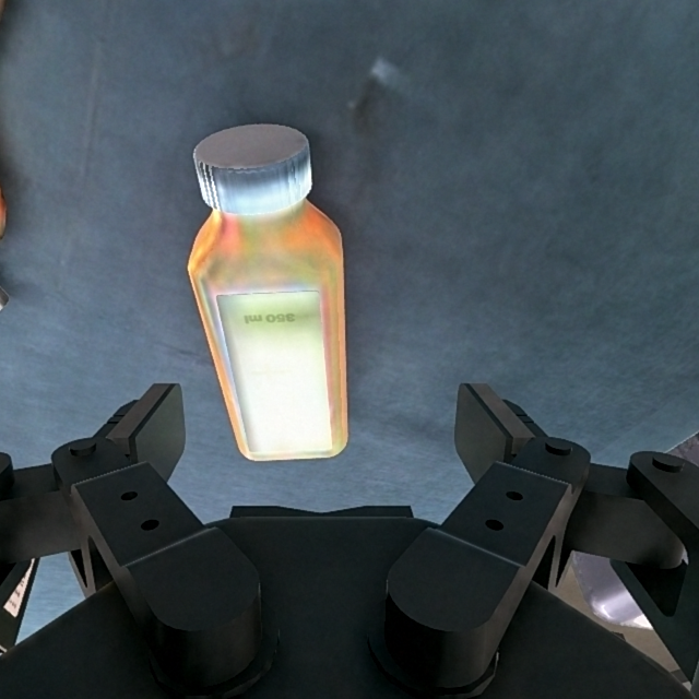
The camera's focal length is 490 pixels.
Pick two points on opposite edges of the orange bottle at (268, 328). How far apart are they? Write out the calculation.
Actual span ≈ 5.9 cm
Endpoints: (206, 332), (344, 325)
Span in pixels = √((344 − 206)² + (332 − 325)²) = 138 px
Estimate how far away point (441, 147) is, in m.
0.196
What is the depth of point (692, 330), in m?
0.268
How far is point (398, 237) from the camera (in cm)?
22.3
